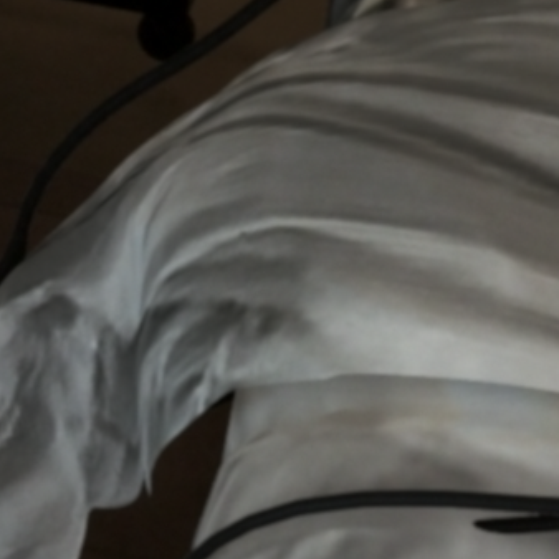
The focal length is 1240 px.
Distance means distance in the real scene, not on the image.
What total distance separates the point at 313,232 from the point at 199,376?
0.162 ft

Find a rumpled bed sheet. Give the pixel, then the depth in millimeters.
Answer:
[315, 243], 335 millimeters

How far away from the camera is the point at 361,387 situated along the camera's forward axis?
0.32 metres

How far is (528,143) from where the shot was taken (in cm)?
36.8

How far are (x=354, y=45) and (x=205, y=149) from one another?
2.78 inches

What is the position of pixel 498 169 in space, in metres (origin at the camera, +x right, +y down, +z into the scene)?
(0.061, -0.030, 0.358)

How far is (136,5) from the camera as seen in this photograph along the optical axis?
161.5cm

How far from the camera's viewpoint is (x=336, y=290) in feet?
1.04

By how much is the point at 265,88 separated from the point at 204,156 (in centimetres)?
3.7

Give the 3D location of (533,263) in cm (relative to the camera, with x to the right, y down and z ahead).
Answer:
(6.4, -0.4, 32.4)

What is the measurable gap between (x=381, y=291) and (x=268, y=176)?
0.220ft

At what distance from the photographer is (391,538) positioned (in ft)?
0.88

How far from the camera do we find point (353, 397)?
12.47 inches

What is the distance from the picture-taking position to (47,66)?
1665mm

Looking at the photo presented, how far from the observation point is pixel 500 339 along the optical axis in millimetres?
297
